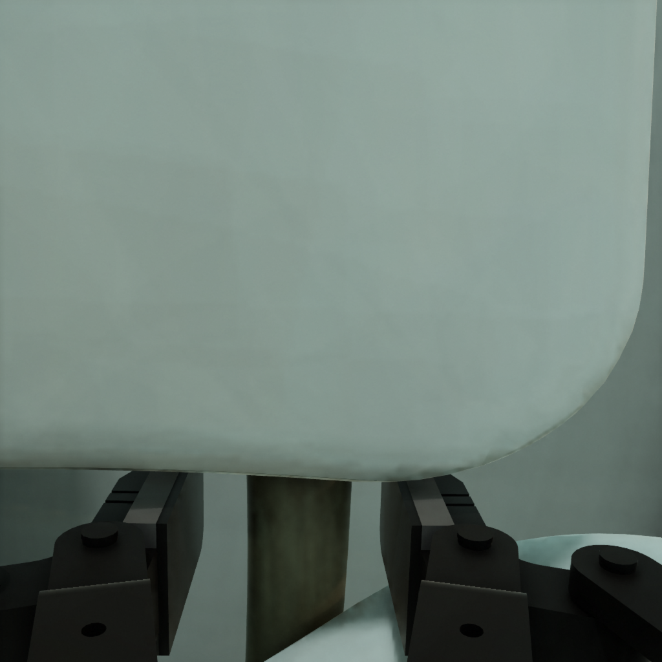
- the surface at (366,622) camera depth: 6 in.
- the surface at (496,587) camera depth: 4 in.
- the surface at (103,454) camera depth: 4 in.
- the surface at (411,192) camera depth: 4 in.
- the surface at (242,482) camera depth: 21 in.
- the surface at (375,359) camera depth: 5 in.
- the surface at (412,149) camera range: 4 in.
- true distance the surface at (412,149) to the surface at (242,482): 18 in.
